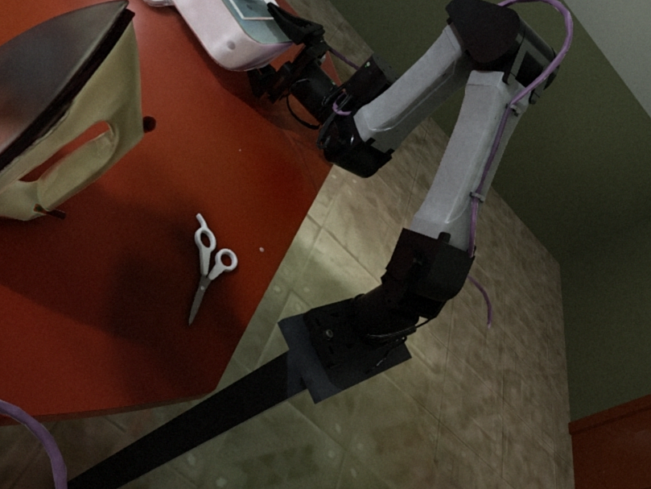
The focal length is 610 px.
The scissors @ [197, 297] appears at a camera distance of 25 in.
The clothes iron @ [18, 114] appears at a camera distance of 17 in.
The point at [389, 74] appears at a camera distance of 34 in.
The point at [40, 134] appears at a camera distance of 17 in.
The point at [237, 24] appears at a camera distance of 32 in.
